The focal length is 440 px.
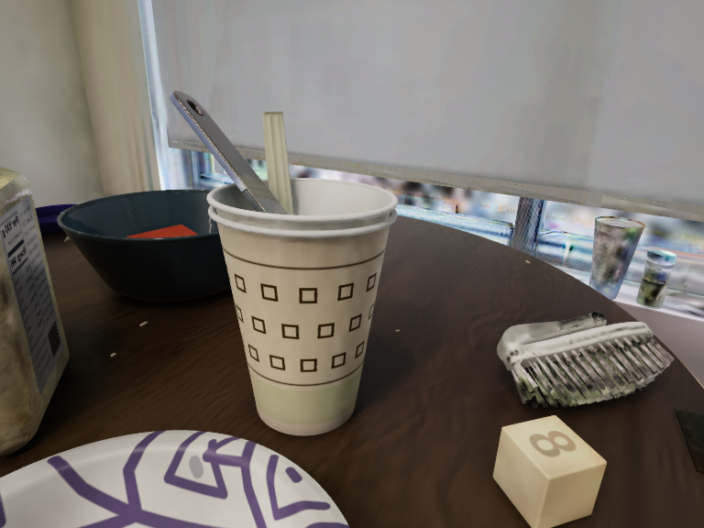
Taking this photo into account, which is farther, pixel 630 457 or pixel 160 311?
pixel 160 311

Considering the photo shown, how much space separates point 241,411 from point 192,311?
0.443 feet

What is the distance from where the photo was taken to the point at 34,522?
0.496 ft

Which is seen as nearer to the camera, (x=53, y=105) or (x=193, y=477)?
(x=193, y=477)

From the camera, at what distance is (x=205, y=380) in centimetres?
26.9

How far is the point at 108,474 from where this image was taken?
16.4cm

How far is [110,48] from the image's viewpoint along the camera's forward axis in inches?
60.15

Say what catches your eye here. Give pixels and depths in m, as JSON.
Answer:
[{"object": "patterned paper cup", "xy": [302, 372], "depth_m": 0.207}, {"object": "wooden number cube", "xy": [529, 460], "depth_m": 0.179}, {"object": "utensil", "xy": [275, 131], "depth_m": 0.235}]

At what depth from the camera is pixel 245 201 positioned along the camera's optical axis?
0.765 ft

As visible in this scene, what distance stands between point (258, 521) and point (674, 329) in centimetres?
94.2

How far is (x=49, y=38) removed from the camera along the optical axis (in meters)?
1.546

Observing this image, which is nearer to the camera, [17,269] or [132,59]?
[17,269]

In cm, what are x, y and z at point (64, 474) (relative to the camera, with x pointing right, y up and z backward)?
(-10.3, -7.5, -15.8)

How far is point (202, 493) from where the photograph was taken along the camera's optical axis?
167 millimetres

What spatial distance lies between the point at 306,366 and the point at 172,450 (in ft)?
0.212

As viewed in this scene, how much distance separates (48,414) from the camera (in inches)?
9.30

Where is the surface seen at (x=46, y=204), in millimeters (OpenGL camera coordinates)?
(-1150, 222, -1655)

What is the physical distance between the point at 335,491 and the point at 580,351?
0.547 ft
